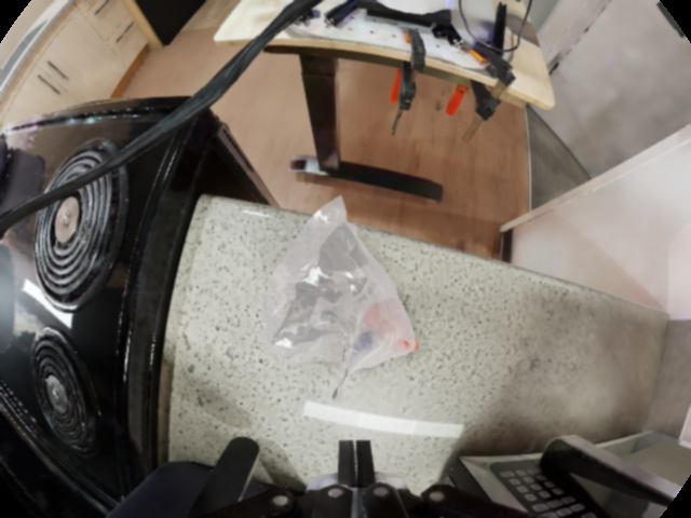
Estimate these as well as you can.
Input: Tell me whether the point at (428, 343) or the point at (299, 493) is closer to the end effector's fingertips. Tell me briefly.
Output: Should be the point at (428, 343).
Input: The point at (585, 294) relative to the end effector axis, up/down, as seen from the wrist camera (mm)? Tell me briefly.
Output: Go 65 mm up.
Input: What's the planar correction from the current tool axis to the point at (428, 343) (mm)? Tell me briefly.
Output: You'd move 83 mm right and 23 mm up.
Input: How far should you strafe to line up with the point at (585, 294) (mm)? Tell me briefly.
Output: Something like 331 mm right.
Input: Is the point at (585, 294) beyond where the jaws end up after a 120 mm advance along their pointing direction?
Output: yes
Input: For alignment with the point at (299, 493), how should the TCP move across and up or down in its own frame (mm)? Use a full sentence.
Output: It's 58 mm left and 166 mm down in the gripper's frame.
